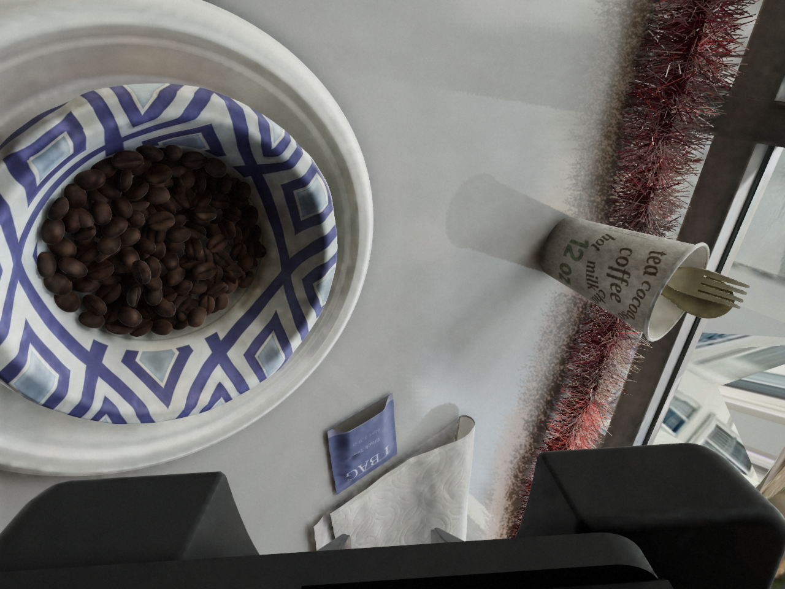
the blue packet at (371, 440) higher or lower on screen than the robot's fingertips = higher
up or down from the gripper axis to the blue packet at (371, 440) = down
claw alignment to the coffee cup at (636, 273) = right: 8.0 in, up: 0.2 in
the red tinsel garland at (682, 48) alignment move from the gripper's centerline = right: 10.2 in, up: 6.9 in
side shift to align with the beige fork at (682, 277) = right: 10.2 in
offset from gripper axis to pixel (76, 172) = left: 4.7 in, up: 4.1 in
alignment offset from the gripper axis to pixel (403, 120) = right: 0.6 in, up: 4.8 in
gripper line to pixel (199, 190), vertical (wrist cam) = up: 3.7 in
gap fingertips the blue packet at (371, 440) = 9.6 in
